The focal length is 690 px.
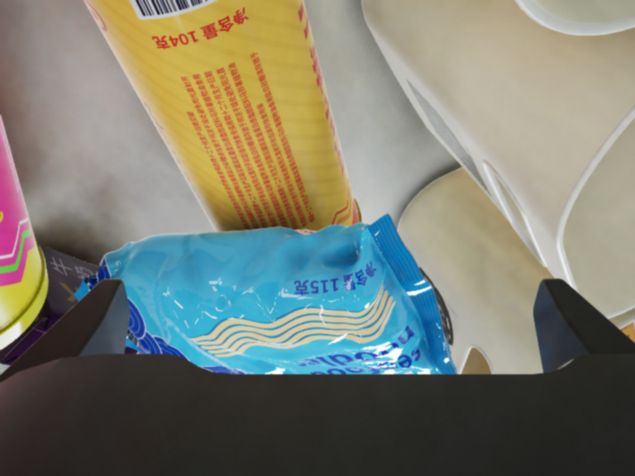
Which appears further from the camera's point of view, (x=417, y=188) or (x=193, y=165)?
(x=417, y=188)

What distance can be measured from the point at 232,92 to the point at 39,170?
0.111 metres

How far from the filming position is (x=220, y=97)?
221 mm

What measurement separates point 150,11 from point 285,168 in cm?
8.2

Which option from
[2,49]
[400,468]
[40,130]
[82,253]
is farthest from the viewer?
[82,253]

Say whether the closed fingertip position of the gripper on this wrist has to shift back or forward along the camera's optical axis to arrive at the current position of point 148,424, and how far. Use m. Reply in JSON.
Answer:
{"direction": "back", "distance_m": 0.118}

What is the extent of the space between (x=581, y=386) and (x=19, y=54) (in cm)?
25.7

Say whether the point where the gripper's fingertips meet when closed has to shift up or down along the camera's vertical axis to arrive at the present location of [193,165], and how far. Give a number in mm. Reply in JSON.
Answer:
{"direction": "up", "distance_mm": 39}

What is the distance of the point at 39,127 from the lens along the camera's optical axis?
0.272m

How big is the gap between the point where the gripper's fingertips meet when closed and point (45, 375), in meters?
0.115

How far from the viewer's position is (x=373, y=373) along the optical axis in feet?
0.949

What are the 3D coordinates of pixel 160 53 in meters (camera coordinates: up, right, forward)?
(0.055, -0.047, 0.206)

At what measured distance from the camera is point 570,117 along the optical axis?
21.2 centimetres

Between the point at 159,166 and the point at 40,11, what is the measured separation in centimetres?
9.3

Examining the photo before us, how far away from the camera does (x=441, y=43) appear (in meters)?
0.257

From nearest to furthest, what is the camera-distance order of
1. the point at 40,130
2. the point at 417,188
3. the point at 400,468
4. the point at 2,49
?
1. the point at 400,468
2. the point at 2,49
3. the point at 40,130
4. the point at 417,188

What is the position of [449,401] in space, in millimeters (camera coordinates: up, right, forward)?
(-7, 6, 31)

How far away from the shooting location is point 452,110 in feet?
0.871

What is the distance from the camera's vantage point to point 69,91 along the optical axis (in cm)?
26.8

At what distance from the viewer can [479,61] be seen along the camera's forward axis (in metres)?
0.242

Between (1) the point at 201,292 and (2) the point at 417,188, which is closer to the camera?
(1) the point at 201,292

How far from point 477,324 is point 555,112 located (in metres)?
0.198

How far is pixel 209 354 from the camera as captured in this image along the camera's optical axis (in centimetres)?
27.5

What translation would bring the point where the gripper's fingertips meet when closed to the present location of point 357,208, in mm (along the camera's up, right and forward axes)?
(27, 17, 192)

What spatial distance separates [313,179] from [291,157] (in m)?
0.020

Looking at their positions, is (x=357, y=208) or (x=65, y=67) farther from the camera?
(x=357, y=208)

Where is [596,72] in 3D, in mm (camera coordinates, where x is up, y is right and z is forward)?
(49, 83, 206)
